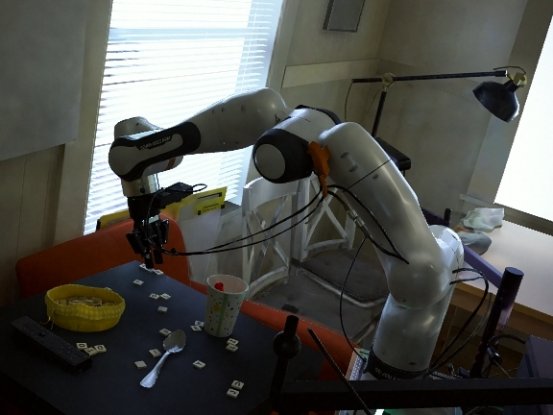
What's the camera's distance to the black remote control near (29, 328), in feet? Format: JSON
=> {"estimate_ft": 4.4}
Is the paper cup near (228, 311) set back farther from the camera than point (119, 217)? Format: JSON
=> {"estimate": false}
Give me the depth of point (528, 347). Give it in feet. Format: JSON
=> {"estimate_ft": 5.1}
